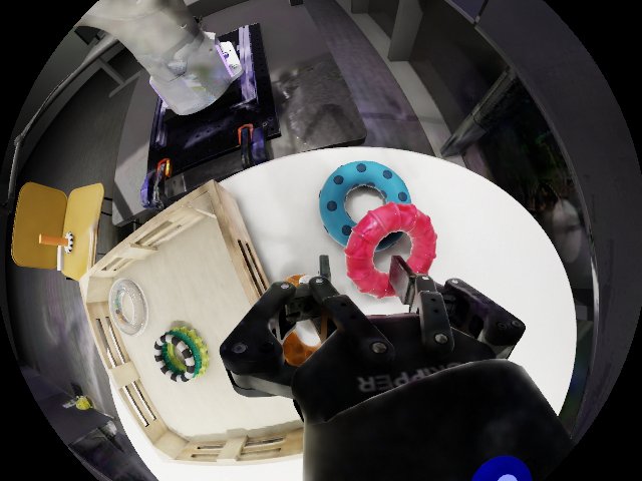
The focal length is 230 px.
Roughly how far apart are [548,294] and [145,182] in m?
0.714

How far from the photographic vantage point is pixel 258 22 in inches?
16.21

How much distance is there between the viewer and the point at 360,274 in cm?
19.0

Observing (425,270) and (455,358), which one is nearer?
(455,358)

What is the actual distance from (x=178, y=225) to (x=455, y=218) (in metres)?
0.331

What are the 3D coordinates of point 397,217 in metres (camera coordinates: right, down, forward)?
(0.063, -0.019, 0.177)

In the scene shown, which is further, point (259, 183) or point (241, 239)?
point (259, 183)

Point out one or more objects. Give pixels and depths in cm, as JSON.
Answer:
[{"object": "blue ring", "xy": [390, 183], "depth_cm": 21.4}, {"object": "stacking post", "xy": [69, 239], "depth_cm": 57.8}, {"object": "clear ring", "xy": [119, 286], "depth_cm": 21.7}, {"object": "dark green ring", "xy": [188, 343], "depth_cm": 20.5}, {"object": "light green ring", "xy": [204, 357], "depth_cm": 21.3}, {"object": "chair", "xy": [79, 222], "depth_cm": 60.8}]

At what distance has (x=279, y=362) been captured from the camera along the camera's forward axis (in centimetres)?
7.2

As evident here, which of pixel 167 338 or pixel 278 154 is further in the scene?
pixel 278 154

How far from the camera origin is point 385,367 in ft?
0.215

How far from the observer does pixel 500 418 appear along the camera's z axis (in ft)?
0.073

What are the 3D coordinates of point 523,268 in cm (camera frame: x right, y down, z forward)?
(28.1, 3.8, 22.3)

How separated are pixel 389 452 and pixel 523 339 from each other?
1.153 ft

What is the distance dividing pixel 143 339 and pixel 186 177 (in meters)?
0.297

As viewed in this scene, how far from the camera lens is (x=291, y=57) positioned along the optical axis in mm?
393

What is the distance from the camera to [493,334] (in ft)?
0.248

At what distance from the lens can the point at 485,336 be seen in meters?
0.081
